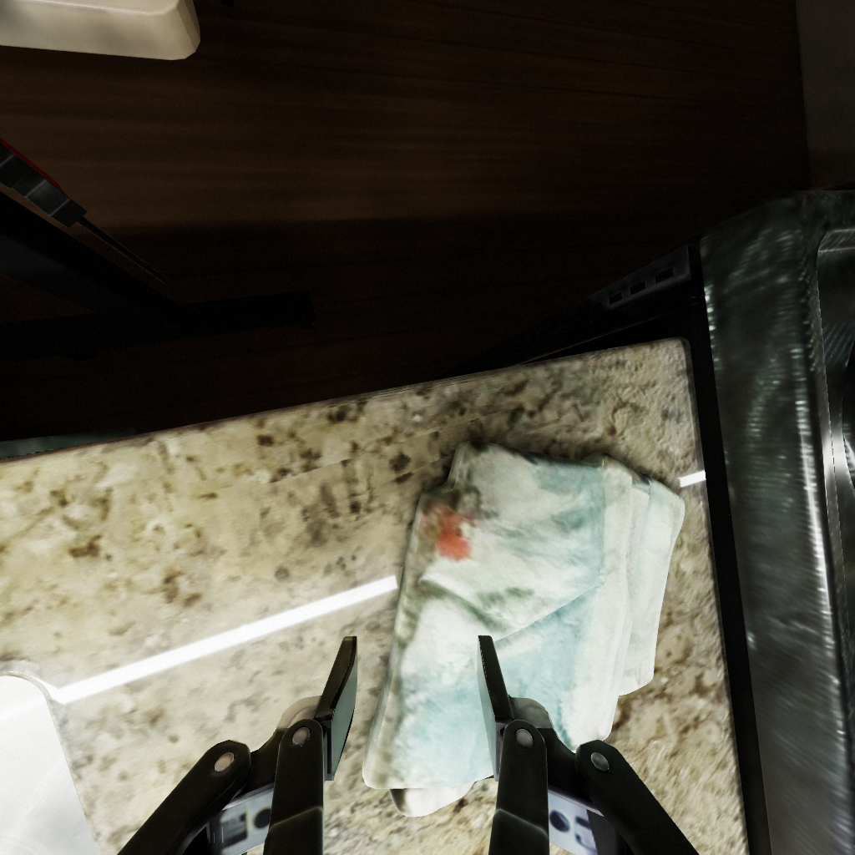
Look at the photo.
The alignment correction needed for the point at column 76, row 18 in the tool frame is 17.2 cm to the left and 30.8 cm up.
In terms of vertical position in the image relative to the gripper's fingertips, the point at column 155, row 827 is further down.
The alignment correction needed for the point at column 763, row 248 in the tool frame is 19.9 cm to the right and 20.6 cm up.
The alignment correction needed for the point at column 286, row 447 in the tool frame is 6.8 cm to the left and 9.3 cm up.
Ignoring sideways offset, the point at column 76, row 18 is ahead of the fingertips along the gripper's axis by 1.9 cm.
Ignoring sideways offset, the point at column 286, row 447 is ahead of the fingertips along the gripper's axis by 1.6 cm.
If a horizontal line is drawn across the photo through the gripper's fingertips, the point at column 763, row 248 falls above it.
